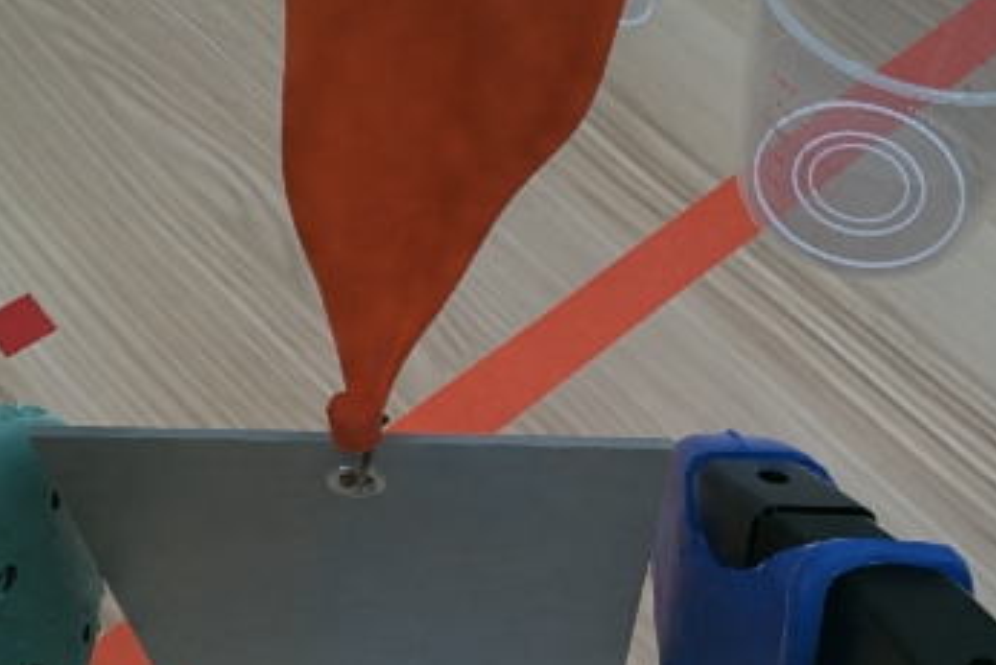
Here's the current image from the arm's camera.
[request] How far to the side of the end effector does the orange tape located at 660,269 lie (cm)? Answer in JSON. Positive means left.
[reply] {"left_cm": -4.8}
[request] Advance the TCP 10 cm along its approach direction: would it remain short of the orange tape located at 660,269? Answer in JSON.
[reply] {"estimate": true}
